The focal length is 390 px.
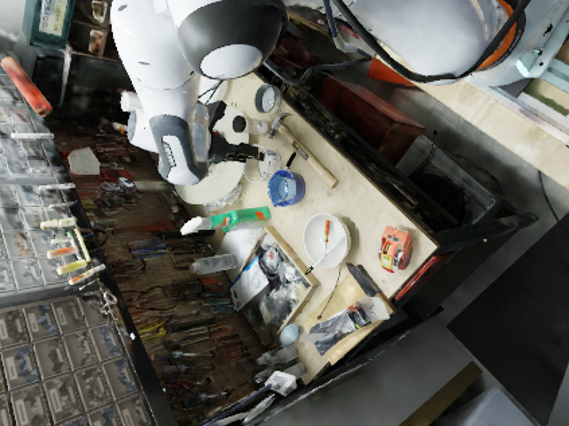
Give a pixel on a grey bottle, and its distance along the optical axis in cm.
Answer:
(201, 265), 124.6 cm

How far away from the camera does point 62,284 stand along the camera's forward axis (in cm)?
78.6

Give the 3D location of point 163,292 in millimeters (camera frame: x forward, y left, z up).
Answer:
(1203, 375, -245)

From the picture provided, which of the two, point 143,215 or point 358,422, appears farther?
point 143,215

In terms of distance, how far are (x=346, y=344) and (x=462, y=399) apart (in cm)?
113.6

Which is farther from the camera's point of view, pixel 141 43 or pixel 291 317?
pixel 291 317

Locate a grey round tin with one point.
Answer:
(269, 89)

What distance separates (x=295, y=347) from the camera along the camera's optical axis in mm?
1170

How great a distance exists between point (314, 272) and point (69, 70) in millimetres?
1257

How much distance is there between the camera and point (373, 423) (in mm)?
1233

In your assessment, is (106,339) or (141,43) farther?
(106,339)

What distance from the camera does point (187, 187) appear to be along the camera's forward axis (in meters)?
1.370

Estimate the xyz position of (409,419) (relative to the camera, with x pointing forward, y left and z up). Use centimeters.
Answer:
(132.2, -41.5, -68.9)

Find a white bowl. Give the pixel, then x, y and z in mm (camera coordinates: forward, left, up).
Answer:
[314, 229], at (1071, -80, -44)

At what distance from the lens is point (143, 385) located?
70.3cm

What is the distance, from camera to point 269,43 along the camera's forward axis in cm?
42.1

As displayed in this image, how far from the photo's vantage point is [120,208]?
1.395 metres

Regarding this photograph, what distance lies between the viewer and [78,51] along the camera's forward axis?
1.507 m

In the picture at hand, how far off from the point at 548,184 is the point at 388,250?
39.69 inches

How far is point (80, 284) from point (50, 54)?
1075 mm
